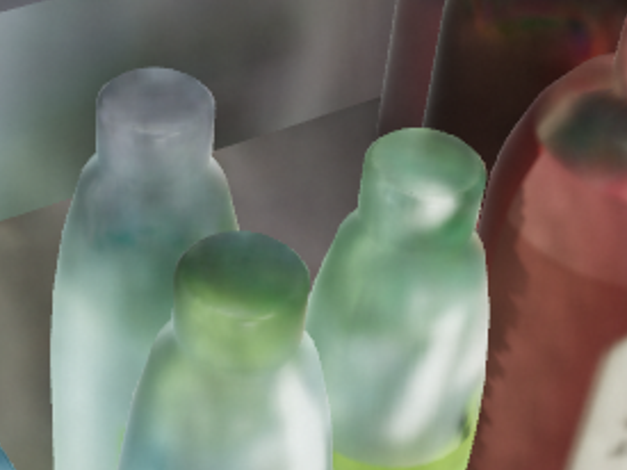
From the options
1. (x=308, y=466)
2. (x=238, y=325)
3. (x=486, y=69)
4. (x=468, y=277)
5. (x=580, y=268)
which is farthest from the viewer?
(x=486, y=69)

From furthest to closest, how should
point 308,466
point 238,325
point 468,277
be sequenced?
1. point 468,277
2. point 308,466
3. point 238,325

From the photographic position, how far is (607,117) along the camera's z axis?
42.6cm

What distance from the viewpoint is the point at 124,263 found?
0.386 m

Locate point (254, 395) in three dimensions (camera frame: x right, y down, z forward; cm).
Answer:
(-1.4, 3.8, 33.4)

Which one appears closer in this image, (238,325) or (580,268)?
(238,325)

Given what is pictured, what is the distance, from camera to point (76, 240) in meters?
0.394

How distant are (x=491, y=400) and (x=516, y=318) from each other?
0.041 metres

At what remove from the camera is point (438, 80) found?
0.533m

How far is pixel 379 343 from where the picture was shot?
1.243 ft

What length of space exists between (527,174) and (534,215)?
1.3 centimetres

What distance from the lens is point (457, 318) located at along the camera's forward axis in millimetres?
378

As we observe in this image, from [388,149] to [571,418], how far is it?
0.148m

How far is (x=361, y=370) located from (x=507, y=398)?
0.111 meters

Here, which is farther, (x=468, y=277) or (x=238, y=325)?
(x=468, y=277)

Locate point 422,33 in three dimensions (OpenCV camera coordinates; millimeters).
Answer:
(48, -88, 612)

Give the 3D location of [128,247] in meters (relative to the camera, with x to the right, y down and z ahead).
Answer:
(-0.050, 0.003, 0.384)

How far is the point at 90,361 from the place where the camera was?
409 millimetres

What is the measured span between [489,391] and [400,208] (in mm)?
148

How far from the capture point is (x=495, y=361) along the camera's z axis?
0.479 metres

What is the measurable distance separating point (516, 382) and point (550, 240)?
0.061 meters

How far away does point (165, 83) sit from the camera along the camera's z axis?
1.254 feet

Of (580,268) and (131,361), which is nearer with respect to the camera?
(131,361)
